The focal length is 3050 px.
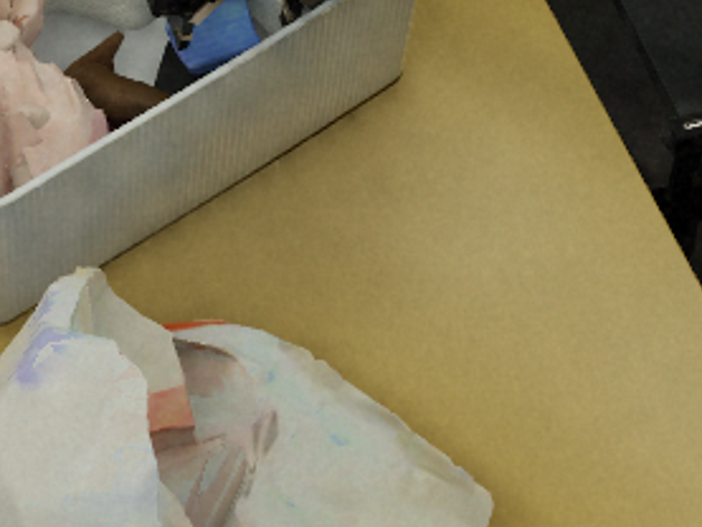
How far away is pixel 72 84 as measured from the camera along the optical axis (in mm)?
1976

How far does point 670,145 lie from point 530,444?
255 millimetres

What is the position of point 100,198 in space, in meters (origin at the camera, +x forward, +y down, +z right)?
(1.953, -0.041, -0.161)

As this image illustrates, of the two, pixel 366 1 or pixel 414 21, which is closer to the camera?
pixel 366 1

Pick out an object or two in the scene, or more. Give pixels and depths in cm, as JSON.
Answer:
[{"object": "white plastic bin", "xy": [239, 130], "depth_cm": 201.3}]

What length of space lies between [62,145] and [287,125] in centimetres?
16.8

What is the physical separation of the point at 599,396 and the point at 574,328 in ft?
0.177

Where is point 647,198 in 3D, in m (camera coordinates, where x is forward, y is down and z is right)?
(2.086, -0.044, 0.201)

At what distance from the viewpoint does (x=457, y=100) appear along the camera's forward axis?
6.966ft

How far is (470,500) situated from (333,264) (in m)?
0.229

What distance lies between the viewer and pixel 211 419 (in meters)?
1.912

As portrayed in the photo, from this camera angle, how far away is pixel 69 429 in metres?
1.708

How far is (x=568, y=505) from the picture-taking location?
6.411ft

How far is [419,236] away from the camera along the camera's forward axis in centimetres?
206.0

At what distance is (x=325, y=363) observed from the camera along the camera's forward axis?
6.339 feet

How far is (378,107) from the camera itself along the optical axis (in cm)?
211.6
